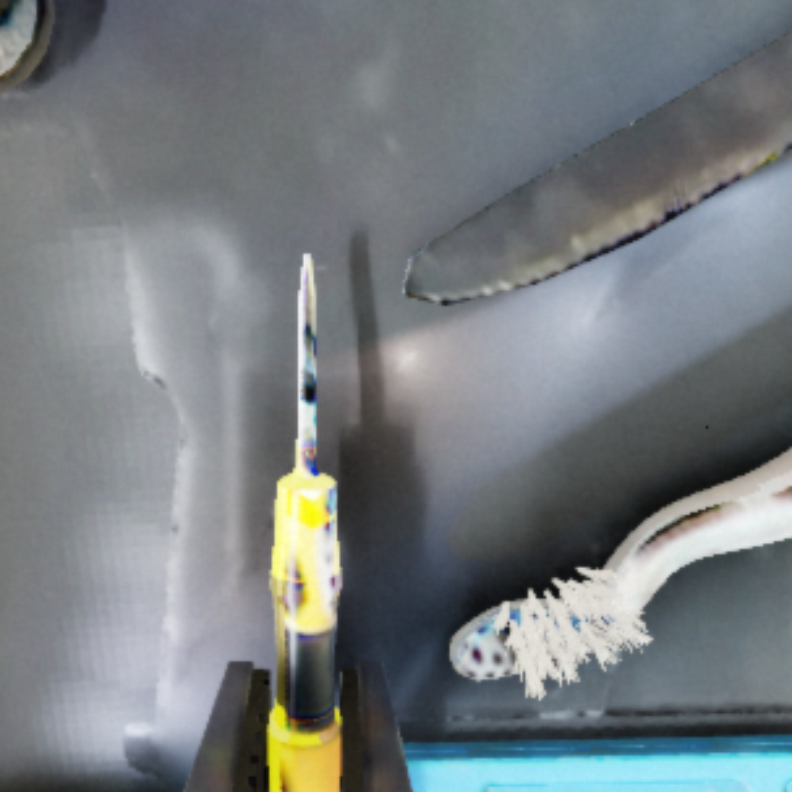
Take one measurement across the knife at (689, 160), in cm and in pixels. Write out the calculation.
Actual size ≈ 1.7 cm
Endpoints: (659, 107), (710, 195)
Apparent size = √((710 - 659)² + (195 - 107)²) = 102 px
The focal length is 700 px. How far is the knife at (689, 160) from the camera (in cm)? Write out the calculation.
Depth = focal length × actual size / apparent size = 700 × 1.7 / 102 = 11.7 cm
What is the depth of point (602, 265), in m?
0.119
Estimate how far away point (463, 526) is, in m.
0.129
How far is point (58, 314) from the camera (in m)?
0.120
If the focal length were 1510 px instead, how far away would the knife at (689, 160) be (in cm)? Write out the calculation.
Depth = focal length × actual size / apparent size = 1510 × 1.7 / 102 = 25.2 cm
